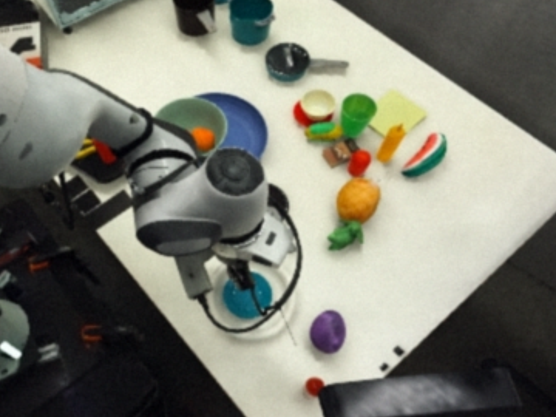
Q1. I need the actual distance from the green cup at (354, 124) to the small cream bowl at (315, 104), not the on-screen one.
1. 9 in
2. 5 in
A1. 2

Q2. I'd like the distance from the camera to the green cup at (354, 124).
1. 61 in
2. 40 in
3. 140 in
4. 92 in
A2. 2

Q3. Tell me: the small cream bowl at (315, 104) or the surface at (284, 308), which is nearer the camera?
1. the surface at (284, 308)
2. the small cream bowl at (315, 104)
A3. 1

Q4. Which is farther from the spot the photo was taken from, the surface at (450, 342) or the surface at (30, 36)?
1. the surface at (30, 36)
2. the surface at (450, 342)
A4. 2

Q5. Camera distance of the surface at (186, 2)?
1. 31 in
2. 74 in
3. 48 in
A5. 3

Q6. depth from camera for the orange pineapple at (352, 200)
1. 90 in
2. 36 in
3. 57 in
4. 23 in
A6. 2

Q7. The surface at (501, 91) closer than the surface at (81, 172)?
1. No
2. Yes
A7. 1

